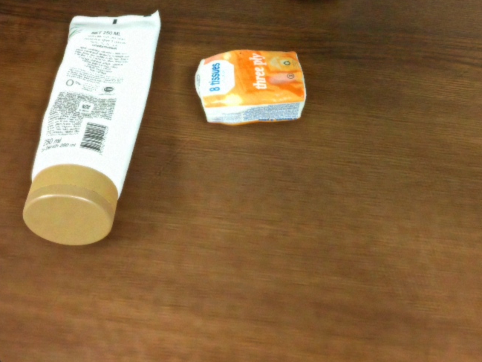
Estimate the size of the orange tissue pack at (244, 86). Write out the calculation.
Actual span ≈ 7.5 cm
Endpoints: (196, 91), (304, 81)
Span in pixels = √((304 - 196)² + (91 - 81)²) = 108 px
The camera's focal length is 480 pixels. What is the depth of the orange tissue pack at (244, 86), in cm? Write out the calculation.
Depth = focal length · actual span / span in pixels = 480 · 7.5 / 108 = 33.3 cm
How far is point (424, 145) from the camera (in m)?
0.349
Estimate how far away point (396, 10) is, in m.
0.442
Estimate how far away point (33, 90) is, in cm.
36.4
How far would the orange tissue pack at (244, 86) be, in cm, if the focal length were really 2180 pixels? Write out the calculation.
Depth = focal length · actual span / span in pixels = 2180 · 7.5 / 108 = 151.4 cm
